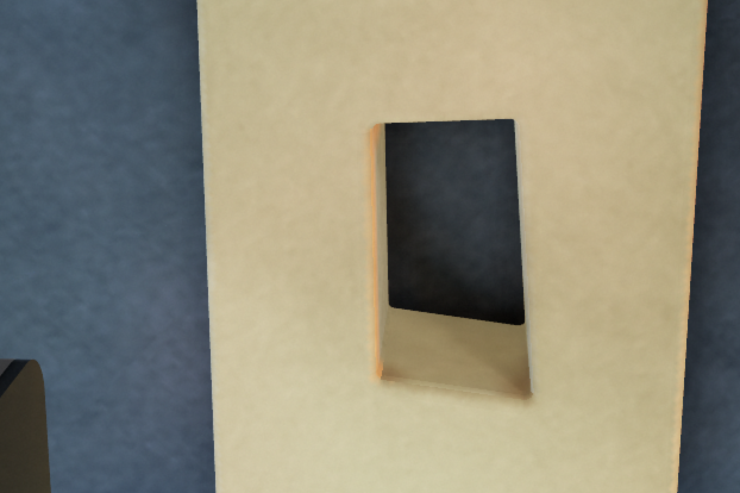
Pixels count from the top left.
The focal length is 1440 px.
How far ahead along the tool axis is the pale yellow block @ x=308, y=1 from the TCP? Give it in inches. ~1.8 inches
What's the left/right, up/down, in/out move that gets the jaws onto pixel x=389, y=37? Give it in inches. 0.4 inches to the left; 1.3 inches up; 1.8 inches forward
Current distance from fingertips to pixel x=436, y=94? Give it in inches. ~2.1 inches
By how much, and which way, is the pale yellow block @ x=308, y=1 off to the side of the gripper? Give it in inches. 0.8 inches to the left
